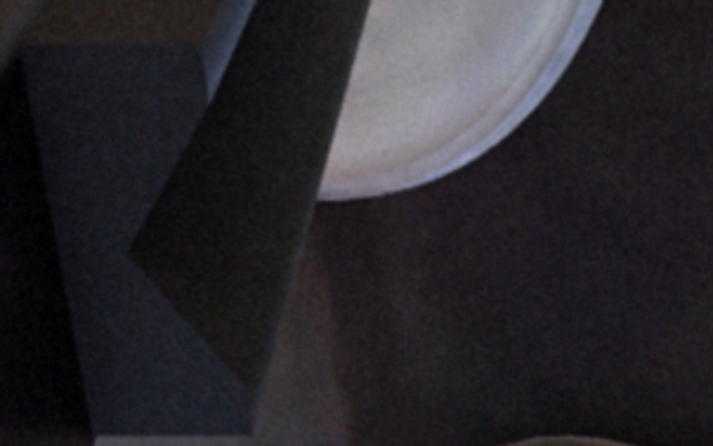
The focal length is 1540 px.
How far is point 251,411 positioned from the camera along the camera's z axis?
0.072m

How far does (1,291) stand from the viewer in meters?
0.062

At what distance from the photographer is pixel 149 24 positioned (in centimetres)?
6.4

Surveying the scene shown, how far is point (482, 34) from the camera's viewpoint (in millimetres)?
183

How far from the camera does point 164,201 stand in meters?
0.073

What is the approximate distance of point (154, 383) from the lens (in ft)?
0.235
